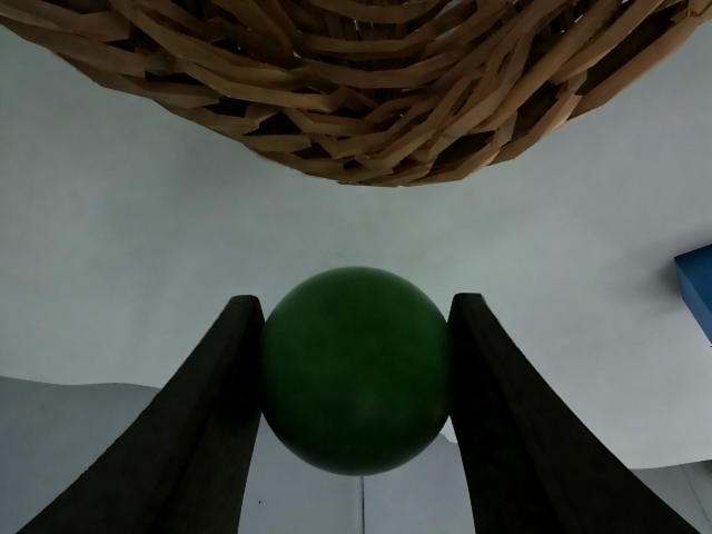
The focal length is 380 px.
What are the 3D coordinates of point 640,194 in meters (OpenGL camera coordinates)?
(0.116, 0.030, -0.154)

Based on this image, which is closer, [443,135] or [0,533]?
[443,135]

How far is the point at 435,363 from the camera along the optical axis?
0.069m

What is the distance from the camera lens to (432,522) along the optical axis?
42.3cm

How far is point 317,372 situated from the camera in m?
0.064

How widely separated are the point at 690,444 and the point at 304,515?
0.552m

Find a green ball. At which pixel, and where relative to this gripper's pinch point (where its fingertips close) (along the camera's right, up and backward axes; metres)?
[340, 358], offset (-0.003, 0.000, 0.030)

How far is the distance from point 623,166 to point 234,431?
0.158 metres

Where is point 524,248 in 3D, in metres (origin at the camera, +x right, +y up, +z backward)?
(0.080, 0.009, -0.180)

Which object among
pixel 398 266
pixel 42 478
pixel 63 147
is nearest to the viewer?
pixel 63 147

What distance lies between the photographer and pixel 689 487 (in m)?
0.773

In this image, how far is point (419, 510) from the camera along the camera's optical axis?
423 millimetres

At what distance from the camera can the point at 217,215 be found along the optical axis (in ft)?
0.519

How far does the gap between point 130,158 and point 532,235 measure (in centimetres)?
16.7

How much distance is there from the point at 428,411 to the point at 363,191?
10.0cm

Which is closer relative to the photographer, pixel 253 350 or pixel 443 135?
pixel 443 135

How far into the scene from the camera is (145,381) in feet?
0.993

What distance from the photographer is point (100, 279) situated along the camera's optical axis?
193mm
